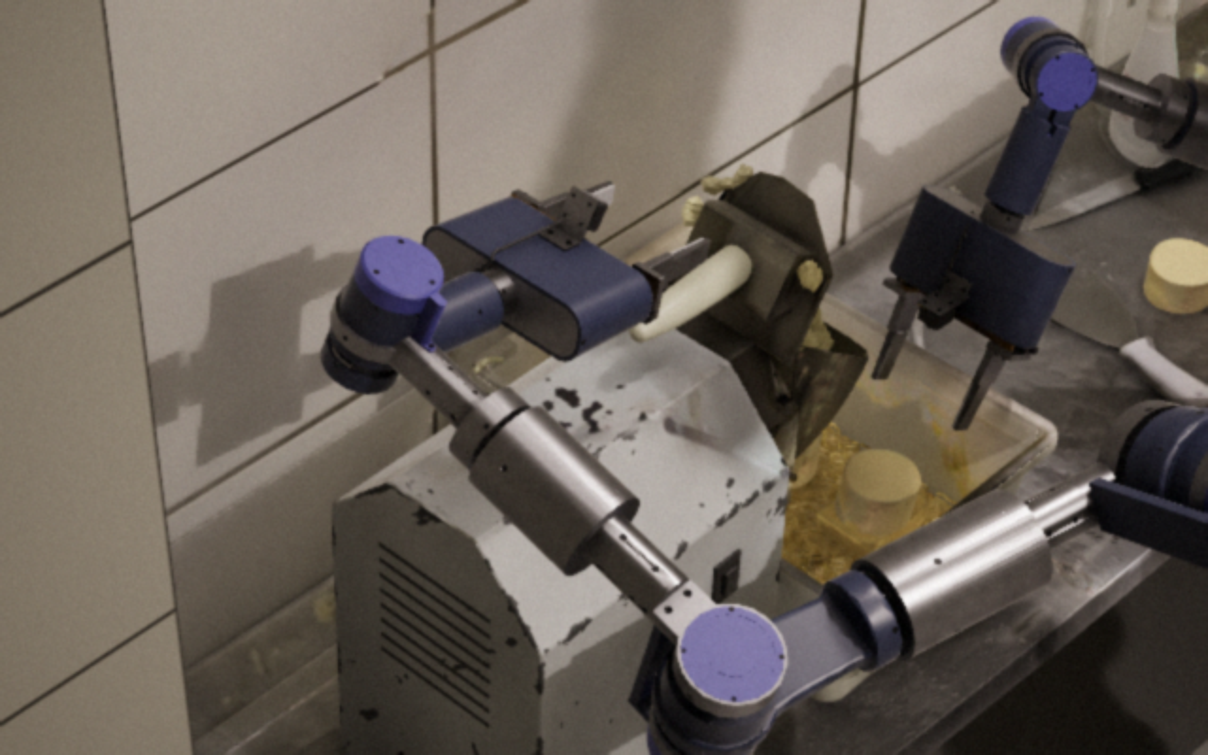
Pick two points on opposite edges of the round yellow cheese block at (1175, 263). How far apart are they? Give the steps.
Actual span ≈ 8.2 cm
Edge pixels: (1175, 237), (1175, 312)
Apparent span = 312 - 237 = 75 px
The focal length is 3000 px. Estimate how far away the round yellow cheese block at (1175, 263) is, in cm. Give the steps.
Distance = focal length · actual span / apparent span = 3000 · 8.2 / 75 = 328.0 cm
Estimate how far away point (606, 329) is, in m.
2.183
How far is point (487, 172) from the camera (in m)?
2.636
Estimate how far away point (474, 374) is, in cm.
271.9
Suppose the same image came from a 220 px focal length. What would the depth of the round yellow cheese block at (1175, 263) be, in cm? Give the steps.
Distance = focal length · actual span / apparent span = 220 · 8.2 / 75 = 24.1 cm
